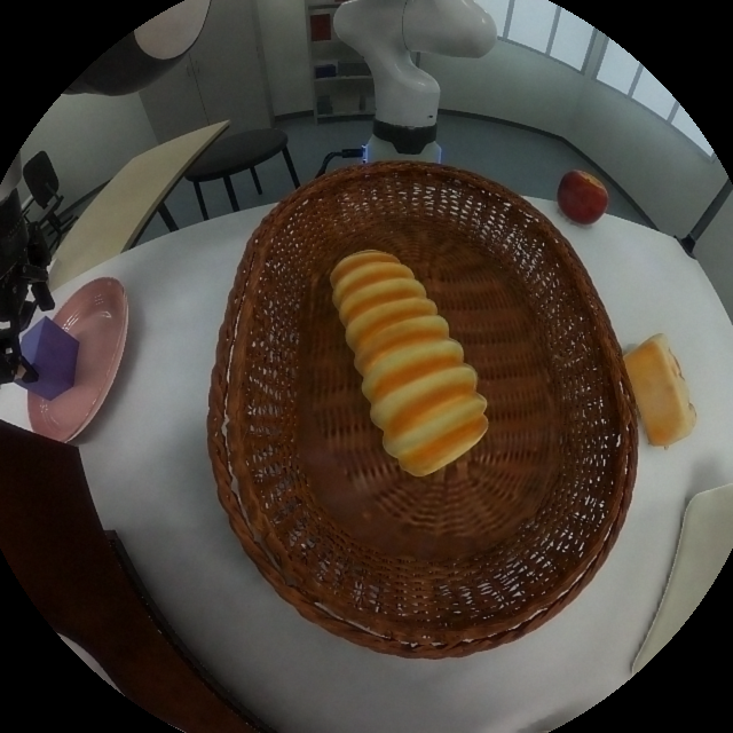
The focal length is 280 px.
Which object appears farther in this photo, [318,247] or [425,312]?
[318,247]

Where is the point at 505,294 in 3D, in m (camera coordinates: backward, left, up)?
(-0.227, -0.125, 0.064)

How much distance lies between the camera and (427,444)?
0.436 ft

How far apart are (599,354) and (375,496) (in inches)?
7.02

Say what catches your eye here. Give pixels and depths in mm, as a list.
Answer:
- red apple (581, 202): 254 mm
- stool (242, 155): 906 mm
- pink plate (108, 307): 226 mm
- striped bread roll (393, 333): 154 mm
- brown wicker basket (466, 275): 235 mm

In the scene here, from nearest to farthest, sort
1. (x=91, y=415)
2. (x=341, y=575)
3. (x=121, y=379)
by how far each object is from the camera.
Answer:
(x=341, y=575) < (x=91, y=415) < (x=121, y=379)

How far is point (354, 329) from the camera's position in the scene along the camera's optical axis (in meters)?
0.166

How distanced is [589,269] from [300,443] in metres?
0.371

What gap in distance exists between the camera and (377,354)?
0.513ft

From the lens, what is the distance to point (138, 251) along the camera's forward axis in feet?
0.882

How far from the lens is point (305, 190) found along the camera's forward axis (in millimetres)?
189

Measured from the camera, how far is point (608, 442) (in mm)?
129

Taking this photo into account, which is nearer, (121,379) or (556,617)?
(556,617)

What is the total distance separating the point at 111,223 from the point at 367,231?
662mm

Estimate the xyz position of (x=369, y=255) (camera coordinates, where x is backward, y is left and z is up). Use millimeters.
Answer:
(-186, -2, 77)

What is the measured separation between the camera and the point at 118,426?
17.9cm

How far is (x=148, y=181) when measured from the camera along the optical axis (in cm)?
48.3

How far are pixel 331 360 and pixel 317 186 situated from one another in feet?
0.461
